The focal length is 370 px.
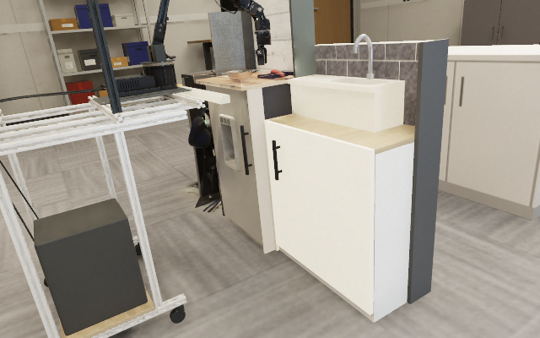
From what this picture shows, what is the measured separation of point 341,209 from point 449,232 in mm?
637

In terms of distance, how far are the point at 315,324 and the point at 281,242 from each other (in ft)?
1.16

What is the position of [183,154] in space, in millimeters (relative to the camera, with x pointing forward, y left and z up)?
(2631, 608, 104)

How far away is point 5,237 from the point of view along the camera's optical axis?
165.6 cm

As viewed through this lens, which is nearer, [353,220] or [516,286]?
[353,220]

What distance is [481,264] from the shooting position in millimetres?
1191

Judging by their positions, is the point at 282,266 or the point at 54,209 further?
the point at 54,209

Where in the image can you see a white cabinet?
(325, 195)

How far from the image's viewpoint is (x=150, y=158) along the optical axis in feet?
8.54

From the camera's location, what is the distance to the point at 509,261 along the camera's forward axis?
1.19 metres

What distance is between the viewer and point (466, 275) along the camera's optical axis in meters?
1.14

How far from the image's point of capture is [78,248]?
2.910 ft

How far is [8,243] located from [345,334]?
1461 mm

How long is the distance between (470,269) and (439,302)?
20.6 centimetres

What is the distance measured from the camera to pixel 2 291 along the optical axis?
4.204 ft

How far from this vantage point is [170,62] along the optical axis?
44.28 inches

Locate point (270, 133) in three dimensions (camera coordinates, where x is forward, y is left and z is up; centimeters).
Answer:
(118.7, -0.1, 11.4)

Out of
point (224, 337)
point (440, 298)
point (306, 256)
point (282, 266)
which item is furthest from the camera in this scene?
point (282, 266)
